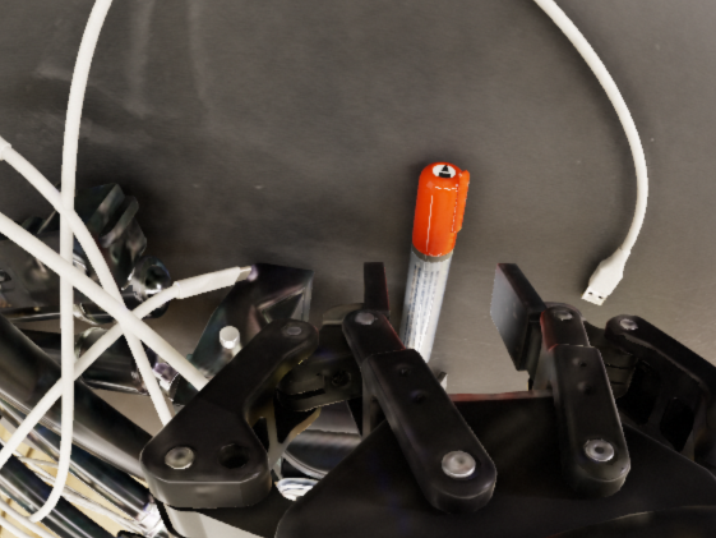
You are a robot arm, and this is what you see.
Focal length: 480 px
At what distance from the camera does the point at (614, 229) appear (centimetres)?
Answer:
About 20.2 cm
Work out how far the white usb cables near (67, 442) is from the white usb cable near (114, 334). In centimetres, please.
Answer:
About 5.1 cm
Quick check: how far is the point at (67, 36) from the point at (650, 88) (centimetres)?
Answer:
About 21.1 cm
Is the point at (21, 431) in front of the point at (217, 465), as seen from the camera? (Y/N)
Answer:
N
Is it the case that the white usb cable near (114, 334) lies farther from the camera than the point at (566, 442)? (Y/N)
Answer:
Y
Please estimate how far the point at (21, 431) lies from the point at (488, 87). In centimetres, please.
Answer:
About 21.4 cm
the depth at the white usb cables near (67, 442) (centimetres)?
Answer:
About 15.8 cm
